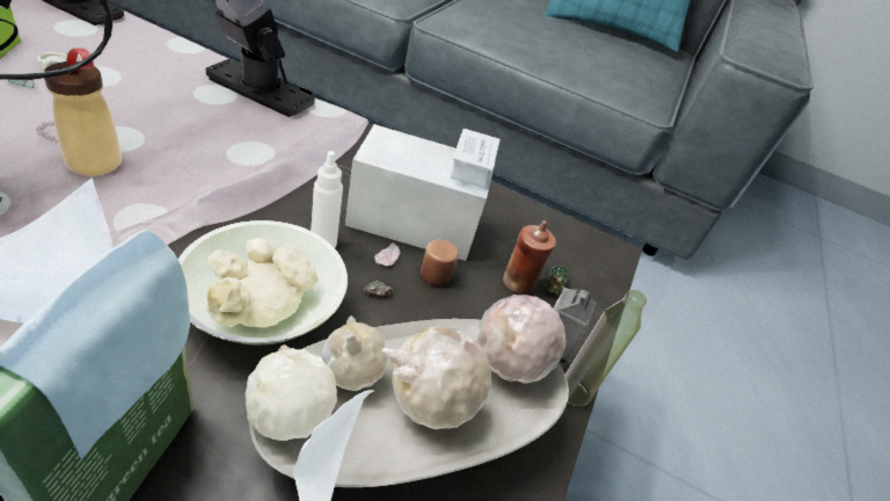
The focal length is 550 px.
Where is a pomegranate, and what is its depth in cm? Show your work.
Position in the image: (520, 322)
Edges: (502, 299), (544, 376)
Apparent size = sqrt((544 - 502)^2 + (376 - 299)^2) = 88 px
Real size: about 8.8 cm
Distance = focal length * real size / apparent size = 550 * 8.8 / 88 = 55.0 cm
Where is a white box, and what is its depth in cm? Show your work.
Position in the image: (402, 175)
Edges: (351, 172), (482, 211)
Apparent size = sqrt((482 - 351)^2 + (211 - 172)^2) = 137 px
Real size: about 18.3 cm
Distance = focal length * real size / apparent size = 550 * 18.3 / 137 = 73.5 cm
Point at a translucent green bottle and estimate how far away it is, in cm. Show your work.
Position in the image: (611, 333)
Edges: (588, 336), (619, 357)
Apparent size = sqrt((619 - 588)^2 + (357 - 336)^2) = 37 px
Real size: about 3.9 cm
Distance = focal length * real size / apparent size = 550 * 3.9 / 37 = 58.0 cm
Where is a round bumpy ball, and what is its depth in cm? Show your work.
Position in the image: (452, 360)
Edges: (419, 331), (464, 423)
Apparent size = sqrt((464 - 419)^2 + (423 - 331)^2) = 102 px
Real size: about 9.2 cm
Distance = focal length * real size / apparent size = 550 * 9.2 / 102 = 49.6 cm
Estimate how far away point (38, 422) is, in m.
0.329
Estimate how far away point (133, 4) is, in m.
1.901
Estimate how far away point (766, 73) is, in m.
1.200
